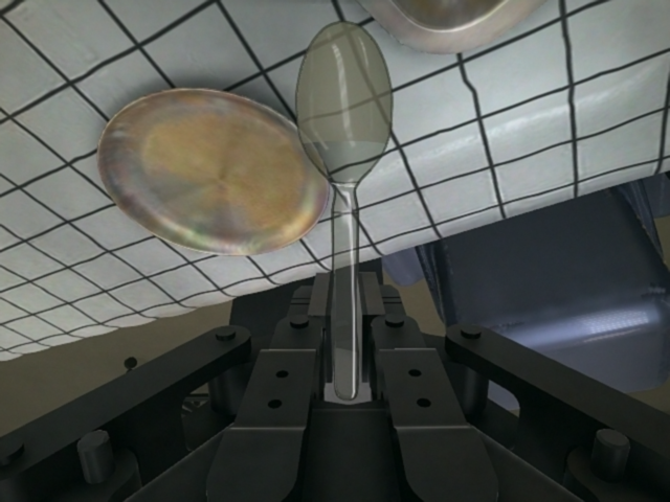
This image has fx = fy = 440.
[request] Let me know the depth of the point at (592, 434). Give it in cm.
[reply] ~8.0 centimetres.
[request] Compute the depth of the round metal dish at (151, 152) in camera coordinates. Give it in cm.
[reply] ~25.9 centimetres.
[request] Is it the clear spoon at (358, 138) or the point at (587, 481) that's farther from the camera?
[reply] The clear spoon at (358, 138).
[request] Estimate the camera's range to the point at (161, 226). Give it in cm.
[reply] ~30.3 centimetres.
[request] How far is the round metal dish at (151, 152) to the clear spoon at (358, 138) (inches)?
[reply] ~6.6 inches.
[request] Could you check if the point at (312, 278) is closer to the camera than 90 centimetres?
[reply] Yes.
